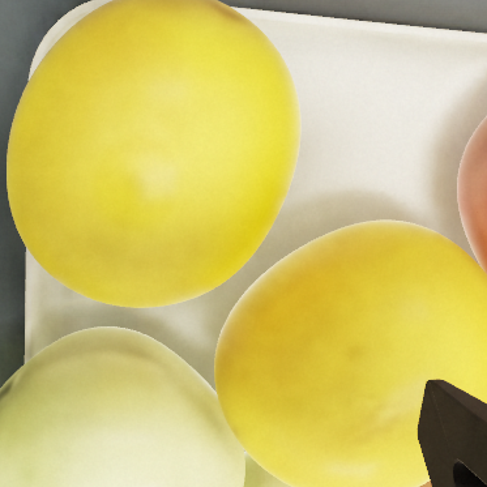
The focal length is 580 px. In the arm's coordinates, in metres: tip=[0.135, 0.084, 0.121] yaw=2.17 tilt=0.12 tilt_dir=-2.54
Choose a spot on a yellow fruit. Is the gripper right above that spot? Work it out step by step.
Yellow fruit: pixel (291, 402)
Spot straight below the gripper: (187, 299)
Error right in the image ≈ 0.028 m
Error up in the image ≈ -0.028 m
Image right, in the arm's axes = (cos(yaw), sin(yaw)) = (cos(2.17), sin(2.17)) = (-0.564, 0.826)
Image up, in the arm's axes = (-sin(yaw), cos(yaw)) = (-0.826, -0.564)
Move = error right × image right + error up × image up = 0.028 × (-0.564, 0.826) + (-0.028) × (-0.826, -0.564) = (0.007, 0.039) m
Goal = tip + move = (0.135, 0.084) + (0.007, 0.039) = (0.142, 0.123) m
Distance to move = √(0.007² + 0.039²) = 0.040 m
Lined up (within 0.02 m)? 0.040 ≥ 0.02, so no
